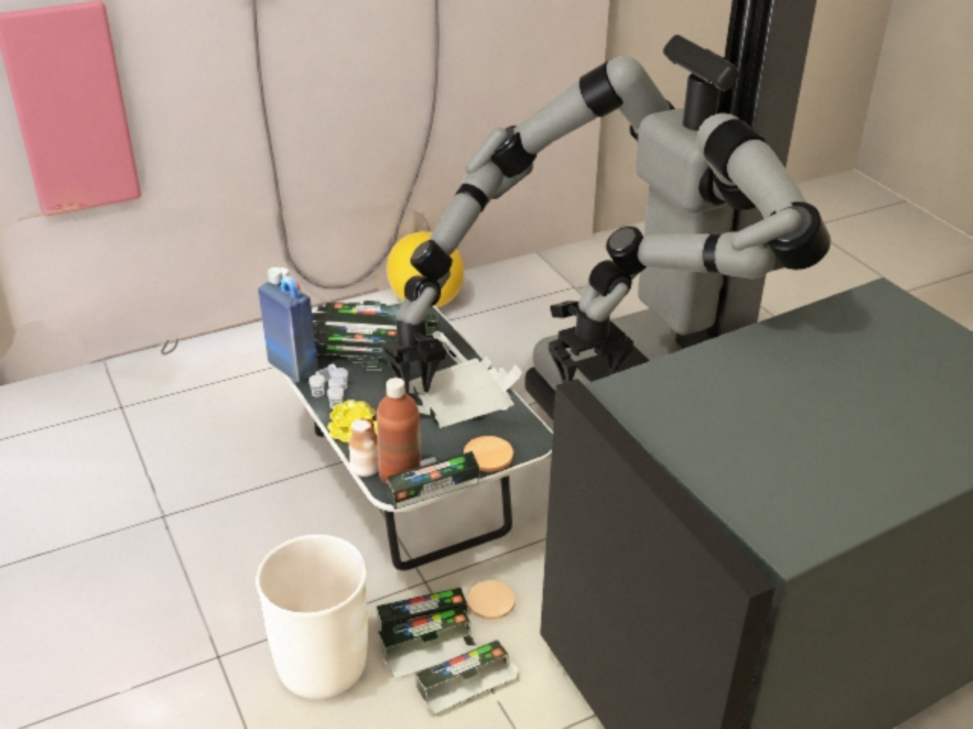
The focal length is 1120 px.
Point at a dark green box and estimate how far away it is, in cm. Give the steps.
Position in the image: (478, 670)
Edges: (421, 695), (509, 657)
Size in the image = sqrt((509 - 421)^2 + (695 - 657)^2) = 96 px
Real size: about 17.0 cm
Distance = focal length * real size / size in the image = 1120 * 17.0 / 96 = 198.3 cm
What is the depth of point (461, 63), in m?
2.719
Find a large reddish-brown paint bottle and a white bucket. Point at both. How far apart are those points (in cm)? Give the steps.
Large reddish-brown paint bottle: at (405, 429), depth: about 188.9 cm
White bucket: at (306, 577), depth: about 195.6 cm
Difference across the image: about 31.9 cm
Depth difference = 195.6 - 188.9 = 6.7 cm
Total distance = sqrt(difference across the image^2 + depth difference^2) = sqrt(31.9^2 + 6.7^2) = 32.6 cm
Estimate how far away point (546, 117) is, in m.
2.148
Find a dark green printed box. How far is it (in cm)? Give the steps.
Position in the image: (400, 488)
Edges: (387, 491), (477, 463)
Size in the image = sqrt((477 - 387)^2 + (491 - 463)^2) = 94 px
Real size: about 16.6 cm
Distance = focal length * real size / size in the image = 1120 * 16.6 / 94 = 197.8 cm
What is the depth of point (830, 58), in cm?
329.5
